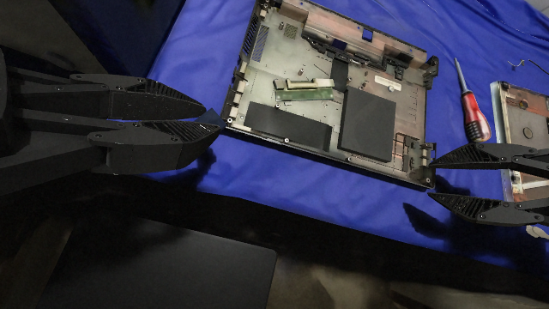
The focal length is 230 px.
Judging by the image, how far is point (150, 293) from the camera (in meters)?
0.620

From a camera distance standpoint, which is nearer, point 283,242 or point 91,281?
point 91,281

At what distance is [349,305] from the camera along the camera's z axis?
1.024 meters

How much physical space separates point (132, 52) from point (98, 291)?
2.178 feet

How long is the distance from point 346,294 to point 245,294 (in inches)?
23.09

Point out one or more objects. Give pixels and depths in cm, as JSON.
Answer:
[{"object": "dark grey flat drive", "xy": [370, 123], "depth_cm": 34.1}, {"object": "small green circuit board", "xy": [282, 92], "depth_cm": 32.7}]

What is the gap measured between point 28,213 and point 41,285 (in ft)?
0.839

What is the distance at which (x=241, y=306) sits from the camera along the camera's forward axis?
667mm

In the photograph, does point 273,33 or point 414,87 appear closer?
point 273,33

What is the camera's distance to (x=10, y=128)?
10.9cm

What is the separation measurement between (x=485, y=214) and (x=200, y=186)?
1.084 ft

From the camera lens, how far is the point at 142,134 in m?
0.145

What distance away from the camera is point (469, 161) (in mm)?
276

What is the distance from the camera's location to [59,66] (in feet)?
0.865

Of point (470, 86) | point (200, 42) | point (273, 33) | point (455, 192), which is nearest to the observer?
point (200, 42)

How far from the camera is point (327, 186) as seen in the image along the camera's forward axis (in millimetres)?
322

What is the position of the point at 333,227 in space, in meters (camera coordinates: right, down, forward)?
(0.281, 0.351, 1.083)

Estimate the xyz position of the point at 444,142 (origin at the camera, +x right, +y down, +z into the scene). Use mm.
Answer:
(296, -20, 393)
